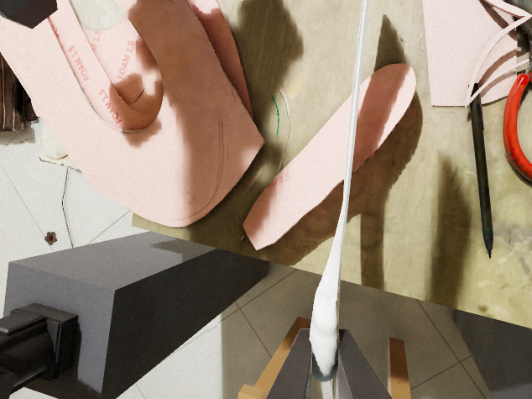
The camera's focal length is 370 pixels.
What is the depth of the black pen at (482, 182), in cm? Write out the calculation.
True span ≈ 13.3 cm
Edge pixels: (474, 98), (490, 257)
Span in pixels = √((490 − 474)² + (257 − 98)²) = 160 px
Distance = focal length × true span ÷ span in pixels = 370 × 13.3 ÷ 160 = 30.8 cm
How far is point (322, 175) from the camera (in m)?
0.312
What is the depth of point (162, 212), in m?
0.373
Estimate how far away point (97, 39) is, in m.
0.382
